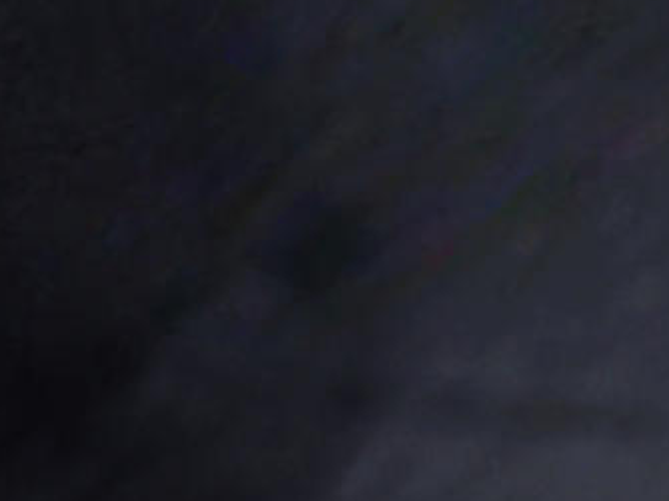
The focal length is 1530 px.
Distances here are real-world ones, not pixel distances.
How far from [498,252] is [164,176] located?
64mm

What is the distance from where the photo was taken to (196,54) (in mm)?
304

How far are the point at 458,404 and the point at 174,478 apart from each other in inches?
1.99

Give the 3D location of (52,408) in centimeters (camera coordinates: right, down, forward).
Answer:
(-4.9, 2.7, 26.5)

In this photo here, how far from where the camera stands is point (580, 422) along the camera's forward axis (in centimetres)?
26.6

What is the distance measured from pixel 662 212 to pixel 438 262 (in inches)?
1.71

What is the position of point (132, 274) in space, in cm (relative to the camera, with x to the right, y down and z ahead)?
(-3.7, 0.4, 27.9)

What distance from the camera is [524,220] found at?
28.6cm

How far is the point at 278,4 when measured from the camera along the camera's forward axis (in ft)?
1.019

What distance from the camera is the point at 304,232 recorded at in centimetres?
28.4

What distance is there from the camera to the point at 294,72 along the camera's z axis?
0.302 meters

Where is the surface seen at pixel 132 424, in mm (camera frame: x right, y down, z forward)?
(-35, 30, 264)

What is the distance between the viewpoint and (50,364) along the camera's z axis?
26.9 centimetres

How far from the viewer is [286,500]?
258mm

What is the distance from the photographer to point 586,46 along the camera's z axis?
12.08 inches

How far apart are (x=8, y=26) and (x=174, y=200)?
0.054 meters
